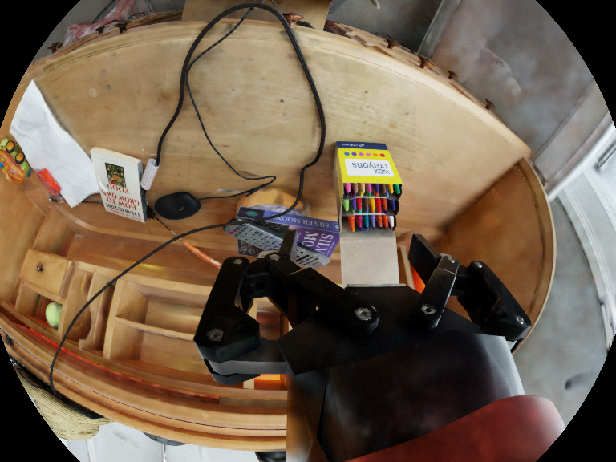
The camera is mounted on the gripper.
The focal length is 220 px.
How does the arm need to move the fingertips, in the gripper frame, to reach the white paperback book at (127, 195) (mm)?
left by 383 mm / up by 5 mm / forward by 155 mm
Which way and how far, on each of its three axes, should the hand travel to reach the spot at (427, 63) (mm)?
right by 149 mm / up by 217 mm / forward by 188 mm
wrist cam: the black power cord at (151, 168) above or below the jaws' center line, how far
Give it in mm.
up by 50 mm
How far does the black power cord at (151, 168) sit to either side of the jaws (mm)?
left by 280 mm
Along the line the hand is pointing, how far ahead of the fingertips does the black power cord at (151, 168) lie (mm)?
126 mm
